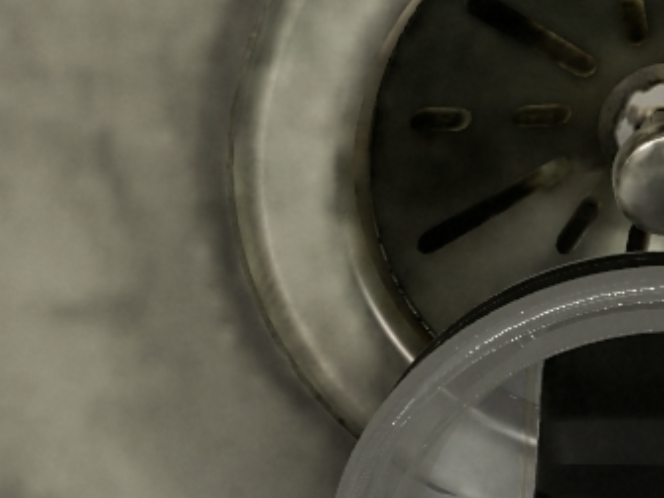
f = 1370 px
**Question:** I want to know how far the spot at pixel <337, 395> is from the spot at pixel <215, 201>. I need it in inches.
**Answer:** 1.4 inches

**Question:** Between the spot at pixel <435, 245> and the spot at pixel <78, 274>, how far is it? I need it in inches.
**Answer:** 1.9 inches

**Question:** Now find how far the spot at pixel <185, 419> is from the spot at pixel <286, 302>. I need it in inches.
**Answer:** 0.9 inches

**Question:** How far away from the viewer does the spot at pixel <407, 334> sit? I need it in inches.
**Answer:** 7.7 inches

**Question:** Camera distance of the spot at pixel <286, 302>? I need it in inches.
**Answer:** 7.5 inches

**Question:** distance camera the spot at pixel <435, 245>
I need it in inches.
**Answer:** 7.5 inches

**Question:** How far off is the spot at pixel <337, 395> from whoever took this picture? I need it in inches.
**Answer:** 7.8 inches

